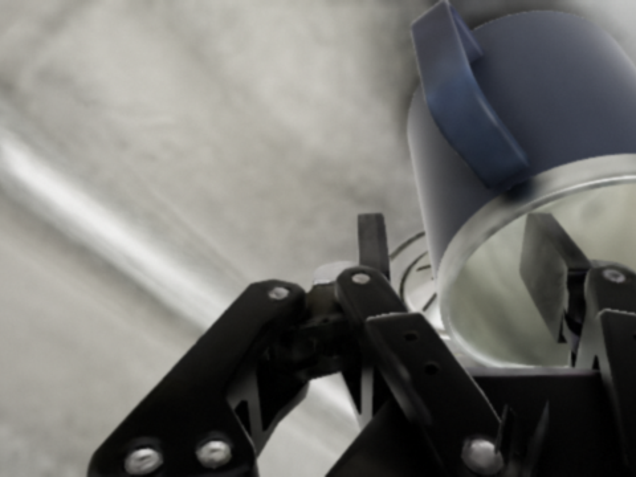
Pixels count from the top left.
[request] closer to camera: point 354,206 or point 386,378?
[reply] point 386,378
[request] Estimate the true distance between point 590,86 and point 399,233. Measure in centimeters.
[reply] about 13.9 cm
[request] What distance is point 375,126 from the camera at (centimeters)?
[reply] about 24.3 cm
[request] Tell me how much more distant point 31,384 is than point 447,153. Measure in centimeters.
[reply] about 4.2 cm
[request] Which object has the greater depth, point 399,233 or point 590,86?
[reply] point 399,233
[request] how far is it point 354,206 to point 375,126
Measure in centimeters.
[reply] about 4.5 cm
